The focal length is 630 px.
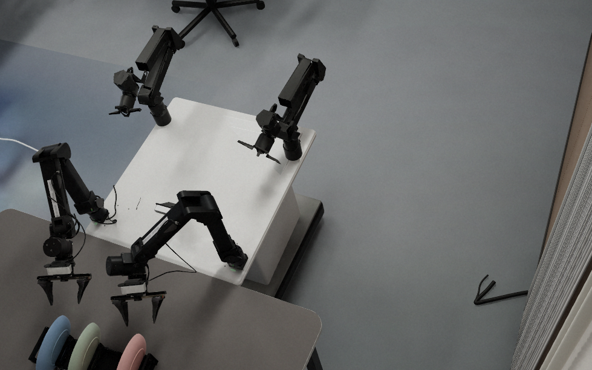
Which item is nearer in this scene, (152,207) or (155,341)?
(155,341)

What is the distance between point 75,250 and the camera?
2351 millimetres

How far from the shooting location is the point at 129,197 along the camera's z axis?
8.032ft

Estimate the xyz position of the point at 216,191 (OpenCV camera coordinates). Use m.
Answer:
(-0.304, 0.027, 2.402)

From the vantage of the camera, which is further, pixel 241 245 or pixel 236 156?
pixel 236 156

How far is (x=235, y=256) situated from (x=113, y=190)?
0.680m

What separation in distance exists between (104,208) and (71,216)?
1.022ft

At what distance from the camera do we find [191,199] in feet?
6.205

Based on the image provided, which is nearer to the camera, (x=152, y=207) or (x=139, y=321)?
(x=139, y=321)

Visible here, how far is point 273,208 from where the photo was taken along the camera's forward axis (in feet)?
7.615

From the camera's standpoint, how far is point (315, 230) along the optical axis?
9.982 ft

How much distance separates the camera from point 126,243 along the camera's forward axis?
7.646 ft

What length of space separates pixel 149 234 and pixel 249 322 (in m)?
0.459

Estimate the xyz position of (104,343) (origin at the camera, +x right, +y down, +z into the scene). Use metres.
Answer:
(-0.647, 0.536, 2.117)

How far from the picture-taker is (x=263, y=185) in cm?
238.6

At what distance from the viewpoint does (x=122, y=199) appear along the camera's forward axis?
2.448 metres

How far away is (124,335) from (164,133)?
2.867 ft
